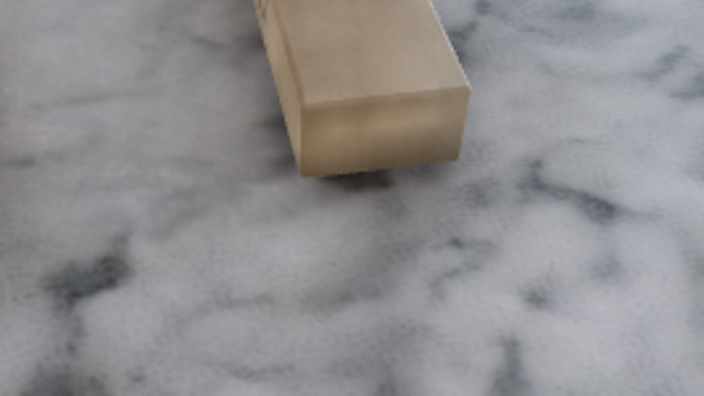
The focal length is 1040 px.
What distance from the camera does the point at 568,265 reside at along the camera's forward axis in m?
0.149

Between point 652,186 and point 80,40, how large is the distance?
9.8 cm

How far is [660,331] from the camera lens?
0.142 metres

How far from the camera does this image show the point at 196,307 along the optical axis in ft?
0.459

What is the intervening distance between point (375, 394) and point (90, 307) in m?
0.040

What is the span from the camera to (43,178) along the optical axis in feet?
0.513

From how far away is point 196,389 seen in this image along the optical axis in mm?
130

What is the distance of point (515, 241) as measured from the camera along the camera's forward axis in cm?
15.2

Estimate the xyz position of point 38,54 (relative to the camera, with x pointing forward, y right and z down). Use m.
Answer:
(0.178, -0.055, -0.025)

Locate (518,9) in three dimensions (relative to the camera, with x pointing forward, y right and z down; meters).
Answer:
(0.194, 0.029, -0.033)

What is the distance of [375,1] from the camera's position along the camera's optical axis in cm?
16.7

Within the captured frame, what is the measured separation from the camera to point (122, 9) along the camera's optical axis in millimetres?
189

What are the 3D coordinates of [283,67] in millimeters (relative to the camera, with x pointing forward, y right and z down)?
(161, -11, -20)

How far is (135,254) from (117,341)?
16 millimetres

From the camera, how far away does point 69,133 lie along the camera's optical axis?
0.538 ft
